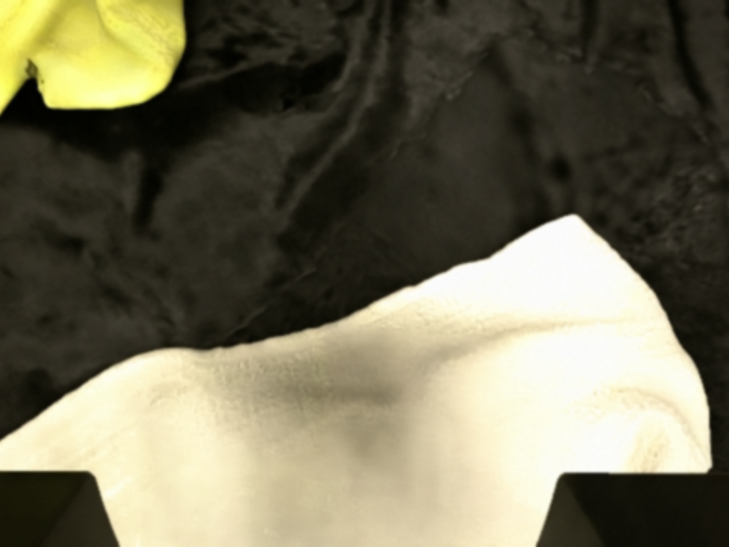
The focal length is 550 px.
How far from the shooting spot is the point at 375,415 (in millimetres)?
194

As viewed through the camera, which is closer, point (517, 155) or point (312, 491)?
point (312, 491)

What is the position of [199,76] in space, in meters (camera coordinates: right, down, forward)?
(-0.063, -0.075, 0.209)

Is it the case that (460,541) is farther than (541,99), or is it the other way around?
(541,99)

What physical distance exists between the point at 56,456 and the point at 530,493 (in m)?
0.178

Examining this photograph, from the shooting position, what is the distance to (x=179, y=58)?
20.5 cm

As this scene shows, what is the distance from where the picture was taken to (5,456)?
20.7 centimetres

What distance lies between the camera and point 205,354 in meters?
0.212

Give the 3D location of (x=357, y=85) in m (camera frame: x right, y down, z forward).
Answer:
(-0.003, -0.074, 0.219)

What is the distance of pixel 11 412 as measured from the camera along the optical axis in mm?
218

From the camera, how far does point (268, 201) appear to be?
218 mm

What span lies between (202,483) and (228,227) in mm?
97

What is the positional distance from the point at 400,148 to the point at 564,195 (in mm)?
70

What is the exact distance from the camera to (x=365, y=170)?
218 millimetres

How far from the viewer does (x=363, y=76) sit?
0.219 m

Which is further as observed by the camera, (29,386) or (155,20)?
(29,386)

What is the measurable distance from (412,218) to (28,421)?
17.4cm

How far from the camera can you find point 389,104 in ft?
0.725

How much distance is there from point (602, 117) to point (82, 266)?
0.706 ft

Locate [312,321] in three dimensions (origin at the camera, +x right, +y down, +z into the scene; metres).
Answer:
(-0.021, 0.019, 0.222)

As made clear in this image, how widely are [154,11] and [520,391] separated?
0.187 m
